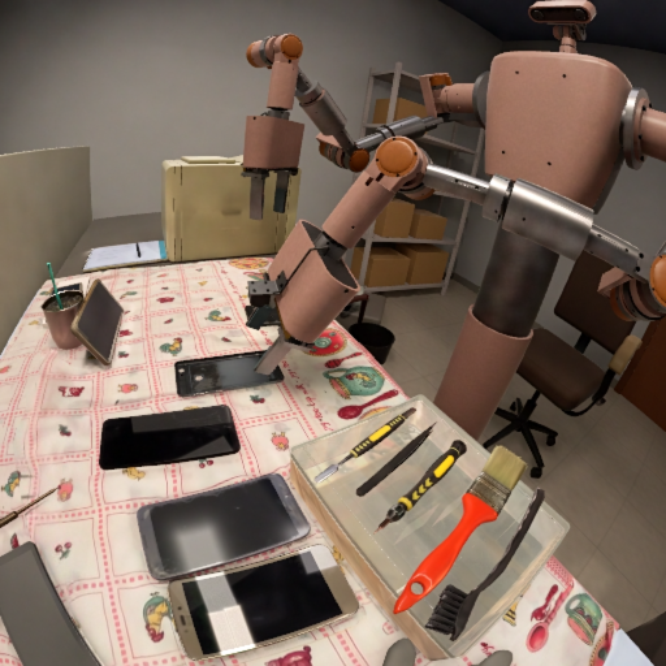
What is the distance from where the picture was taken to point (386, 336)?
6.629ft

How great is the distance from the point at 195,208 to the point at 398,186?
60.4 centimetres

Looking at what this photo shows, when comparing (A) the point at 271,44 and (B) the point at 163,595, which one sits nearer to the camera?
(B) the point at 163,595

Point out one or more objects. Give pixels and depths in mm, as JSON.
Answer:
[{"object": "black tweezers", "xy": [375, 481], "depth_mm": 278}, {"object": "office chair", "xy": [553, 355], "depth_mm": 1252}, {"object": "black phone back cover", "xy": [236, 375], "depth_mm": 459}, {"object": "gold phone", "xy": [204, 627], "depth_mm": 174}, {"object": "copper-brown cup", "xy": [55, 308], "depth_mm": 410}, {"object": "paint brush", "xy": [498, 465], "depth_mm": 293}]

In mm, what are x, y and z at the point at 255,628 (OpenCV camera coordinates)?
(-59, 227, 183)

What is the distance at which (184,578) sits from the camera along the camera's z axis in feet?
0.701

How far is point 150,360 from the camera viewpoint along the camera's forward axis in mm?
451

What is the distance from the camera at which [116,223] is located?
1.112 meters

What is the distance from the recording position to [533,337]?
1.376m

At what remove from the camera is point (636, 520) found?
101.1cm

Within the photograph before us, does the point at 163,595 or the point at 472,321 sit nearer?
the point at 163,595

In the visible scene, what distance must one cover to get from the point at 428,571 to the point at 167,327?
530 mm

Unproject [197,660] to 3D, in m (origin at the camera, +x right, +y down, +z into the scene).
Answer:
(-0.100, 0.241, 0.148)

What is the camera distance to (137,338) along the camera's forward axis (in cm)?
49.3

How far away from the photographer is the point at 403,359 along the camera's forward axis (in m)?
2.040

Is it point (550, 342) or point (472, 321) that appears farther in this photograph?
point (550, 342)

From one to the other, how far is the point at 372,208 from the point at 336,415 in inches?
9.98

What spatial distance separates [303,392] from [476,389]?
50.4 cm
